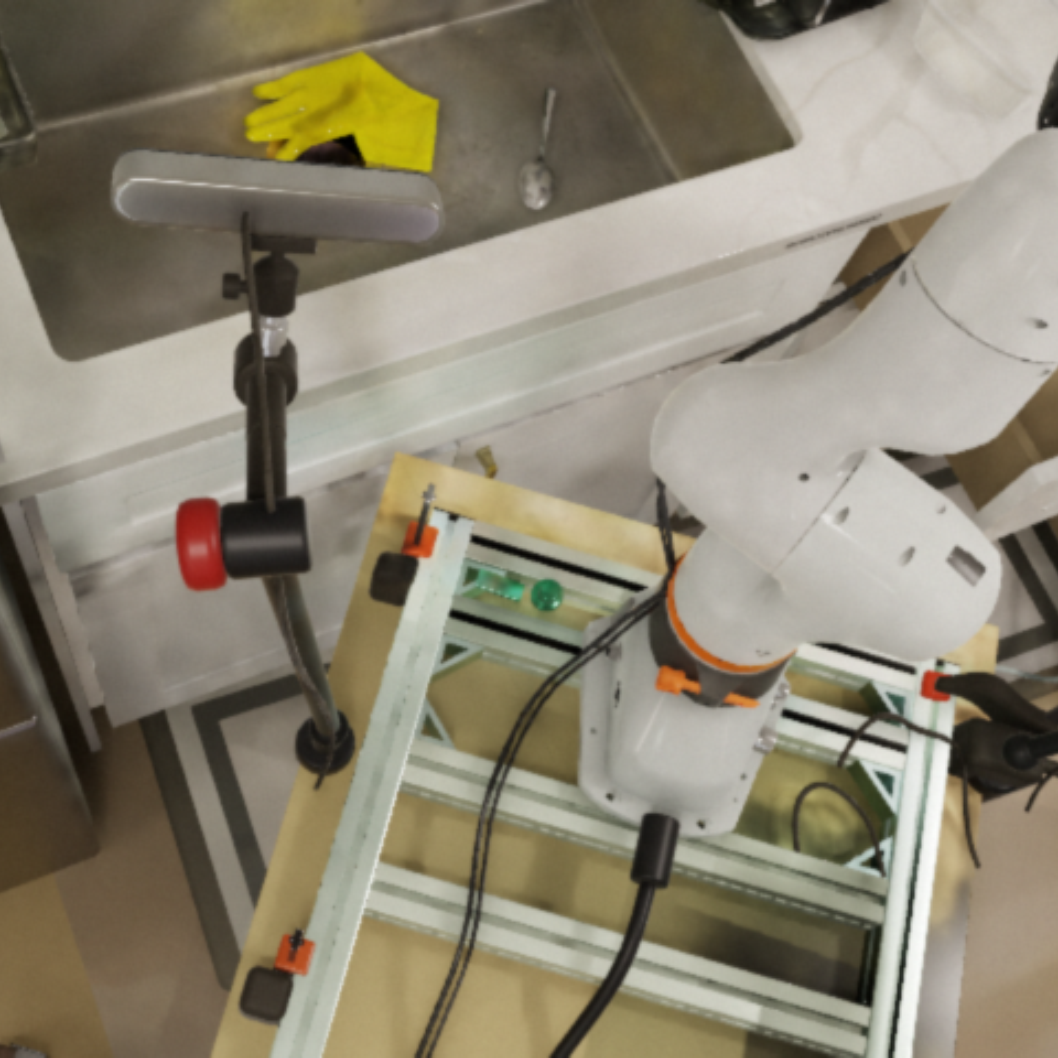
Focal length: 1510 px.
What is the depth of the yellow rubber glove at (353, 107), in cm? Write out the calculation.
Real size ≈ 17.6 cm
Opposite edges: (273, 102), (436, 114)
Size in the image = √((436 - 273)² + (114 - 102)²) = 163 px
Distance = focal length · real size / size in the image = 1510 · 17.6 / 163 = 163.0 cm
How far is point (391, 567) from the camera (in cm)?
133.9
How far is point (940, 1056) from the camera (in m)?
1.277
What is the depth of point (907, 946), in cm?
127.4
